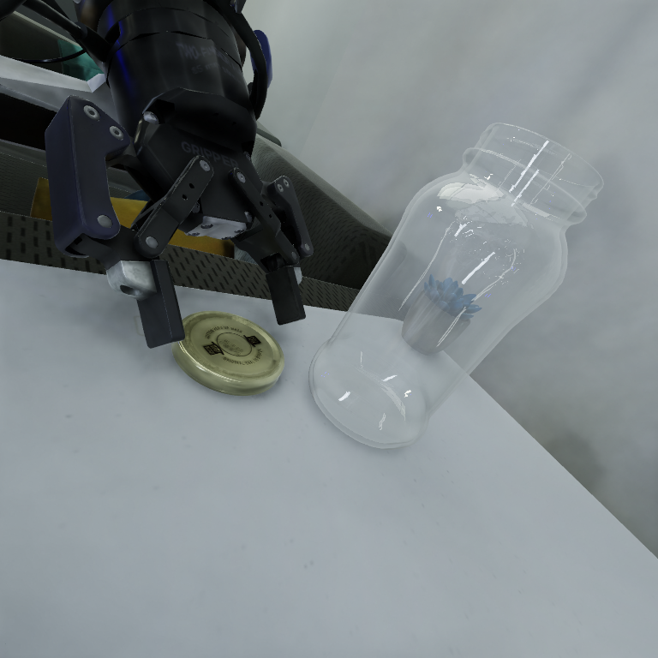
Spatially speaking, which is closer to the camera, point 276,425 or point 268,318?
point 276,425

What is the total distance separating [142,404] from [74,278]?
99mm

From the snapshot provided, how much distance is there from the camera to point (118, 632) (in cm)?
9.1

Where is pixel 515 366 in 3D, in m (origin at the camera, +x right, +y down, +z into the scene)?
(0.299, 0.060, 0.537)

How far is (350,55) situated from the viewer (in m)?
0.893

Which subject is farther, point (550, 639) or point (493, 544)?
point (493, 544)

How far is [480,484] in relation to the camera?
0.740ft

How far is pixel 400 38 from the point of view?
76.9 cm

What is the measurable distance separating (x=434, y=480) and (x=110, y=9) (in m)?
0.305

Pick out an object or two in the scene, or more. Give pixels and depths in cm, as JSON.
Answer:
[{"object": "clear glass jar", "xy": [481, 249], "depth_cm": 14.0}, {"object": "round jar lid", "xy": [246, 367], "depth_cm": 19.0}]

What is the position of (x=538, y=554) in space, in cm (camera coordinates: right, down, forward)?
(12.4, 13.4, 19.8)

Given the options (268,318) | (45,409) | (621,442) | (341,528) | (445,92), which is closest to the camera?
(45,409)

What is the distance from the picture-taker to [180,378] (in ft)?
0.567

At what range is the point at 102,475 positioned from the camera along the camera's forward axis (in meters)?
0.120

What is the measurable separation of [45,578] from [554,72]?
77.6cm

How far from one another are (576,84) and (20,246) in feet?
2.413

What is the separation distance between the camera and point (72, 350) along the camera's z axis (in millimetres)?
155

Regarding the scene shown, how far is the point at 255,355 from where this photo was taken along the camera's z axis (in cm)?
20.2
